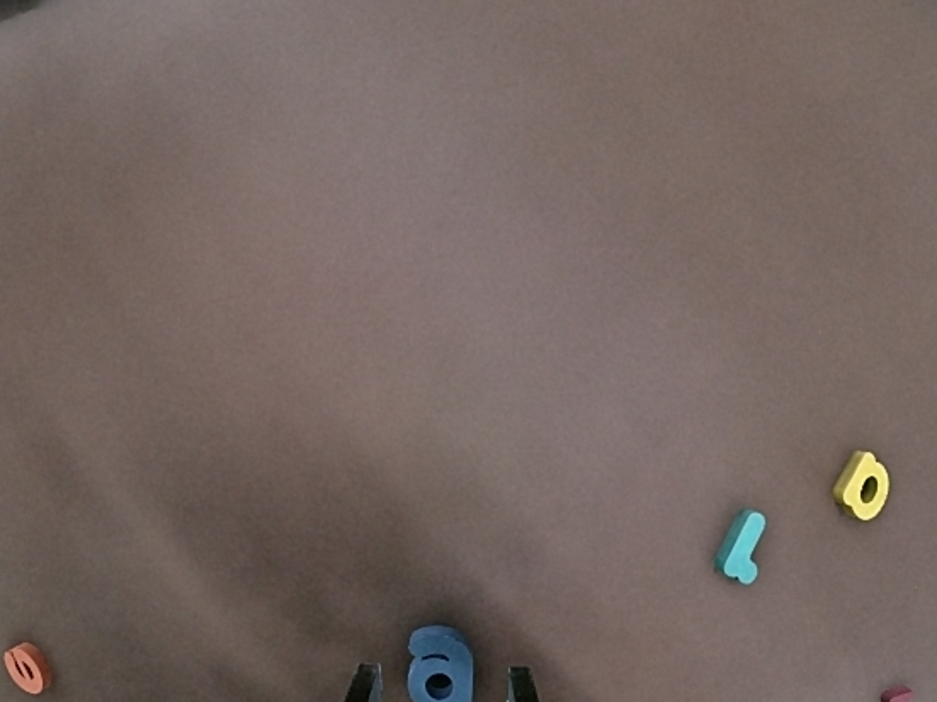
Tool tip moves 0.033m along its heading. Still short of the yellow letter at [866, 464] afterwards? Yes or no?
=> no
Estimate how far the teal letter at [745, 571] sits to the left or right of the gripper tips. [m]
=> 0.111m to the right
How should I move, left or right, to get my gripper in line with the yellow letter at [866, 464]?
=> right
What is the projected distance from the fingertips to the teal letter at [745, 571] along the approach direction in m?
=> 0.015m
wrist camera vertical offset from the tool axis to the blue letter at [427, 648]
[m]
=> 0.009m up
Say the move that gets the fingers lined up with the orange letter at [36, 668]. [m]
=> 0.197m to the left, 0.029m down
Relative distance to fingertips: is the spot at [497, 131] or the spot at [208, 571] closer?
=> the spot at [208, 571]
